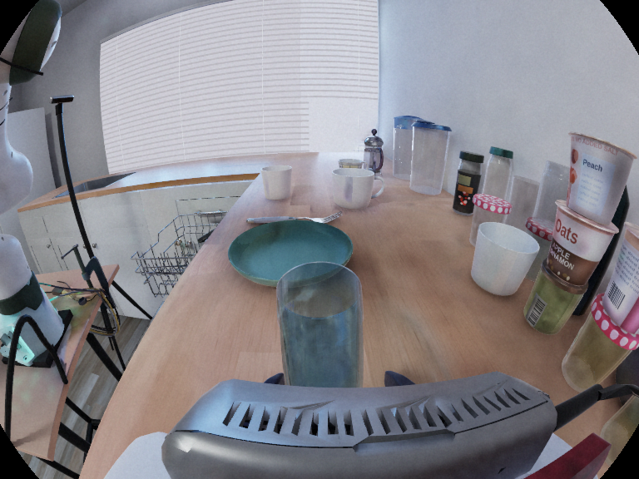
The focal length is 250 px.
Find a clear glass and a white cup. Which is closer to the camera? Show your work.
Clear glass: at (325, 344), depth ≈ 16.9 cm
White cup: at (280, 190), depth ≈ 64.6 cm
Comparison: 16.9 < 64.6
Closer: clear glass
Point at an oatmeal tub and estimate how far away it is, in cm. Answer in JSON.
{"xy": [571, 265], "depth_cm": 17.9}
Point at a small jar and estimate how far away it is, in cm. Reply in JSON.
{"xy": [574, 364], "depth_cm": 14.4}
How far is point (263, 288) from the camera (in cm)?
32.8
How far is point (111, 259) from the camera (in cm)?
113.4
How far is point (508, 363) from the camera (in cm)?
19.5
